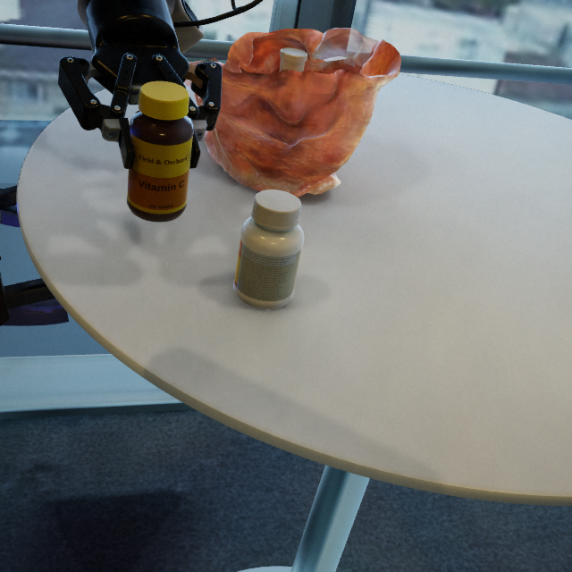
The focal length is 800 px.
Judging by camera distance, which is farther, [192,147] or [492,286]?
[492,286]

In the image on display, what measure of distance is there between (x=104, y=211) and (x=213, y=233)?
0.367 feet

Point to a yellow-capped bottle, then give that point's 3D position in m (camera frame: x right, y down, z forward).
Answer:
[163,180], at (-0.098, -0.085, 0.642)

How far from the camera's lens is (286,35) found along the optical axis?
0.95 m

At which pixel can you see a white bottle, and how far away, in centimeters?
(266,250), 66.9 centimeters

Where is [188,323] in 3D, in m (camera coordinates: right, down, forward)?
(-0.082, 0.031, 0.672)

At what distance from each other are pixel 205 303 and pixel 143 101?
182mm

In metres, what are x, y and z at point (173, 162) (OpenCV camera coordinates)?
(-0.089, -0.098, 0.636)

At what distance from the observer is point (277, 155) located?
2.836 feet

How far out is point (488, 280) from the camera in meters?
0.81

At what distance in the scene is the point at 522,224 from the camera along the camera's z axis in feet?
3.04

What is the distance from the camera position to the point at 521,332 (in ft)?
2.42

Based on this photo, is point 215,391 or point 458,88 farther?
point 458,88

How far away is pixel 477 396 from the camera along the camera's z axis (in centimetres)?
65.0

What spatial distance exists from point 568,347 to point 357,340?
201 millimetres

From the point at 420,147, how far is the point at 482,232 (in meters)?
0.23

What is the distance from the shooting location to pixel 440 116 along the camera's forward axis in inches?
46.69

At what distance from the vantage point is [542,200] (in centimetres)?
99.1

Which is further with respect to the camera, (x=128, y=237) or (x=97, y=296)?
(x=128, y=237)
